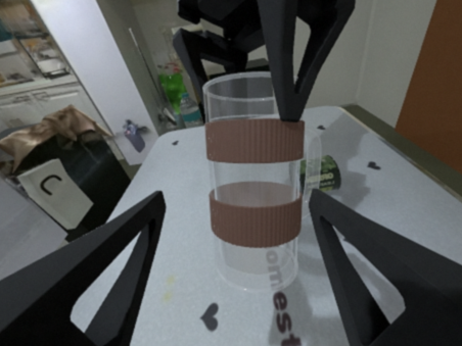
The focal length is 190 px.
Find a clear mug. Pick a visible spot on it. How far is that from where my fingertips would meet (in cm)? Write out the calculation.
Where the fingertips would meet: pixel (238, 198), depth ≈ 11.1 cm
Clear mug: pixel (249, 189), depth ≈ 11.0 cm
Ahead = object depth − fingertip depth = 11.0 − 11.1 = -0.1 cm
Right of the fingertips ≈ 0.7 cm
Down from the fingertips ≈ -0.5 cm
Total distance = √(ahead² + right² + down²) = √((-0.1)² + 0.7² + (-0.5)²) = 0.9 cm
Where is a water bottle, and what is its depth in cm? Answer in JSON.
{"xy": [187, 102], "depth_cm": 163.0}
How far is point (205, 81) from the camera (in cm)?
15.2
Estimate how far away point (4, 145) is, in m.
0.70
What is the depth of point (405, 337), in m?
0.05
